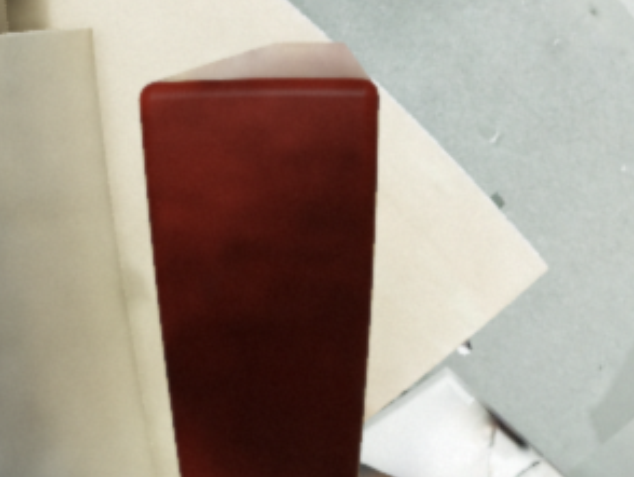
Operator: What's the distance to the red rectangular block near (285,311) from the camera position? Reply in plain English.
Robot: About 0.108 metres.
Operator: Quick sanity check: point (479,180) more than 0.74 metres out from the camera? Answer yes or no.
Robot: yes
Operator: Depth reading at point (613,283)? Reply in plain English.
Robot: Looks like 1.315 metres.
Operator: How far is it from the red rectangular block near (285,311) over to point (479,180)? Reply in plain English.
Robot: Close to 1.200 metres.
Operator: From where the camera stands, is point (356,307) or point (52,156) closer? Reply in plain English.
Robot: point (356,307)
Operator: Which would the camera see as farther away: point (175,115) or point (550,298)? Reply in plain English.
Robot: That would be point (550,298).
Operator: distance from camera to point (486,316)? Reply in plain English.
Robot: Approximately 0.377 metres.
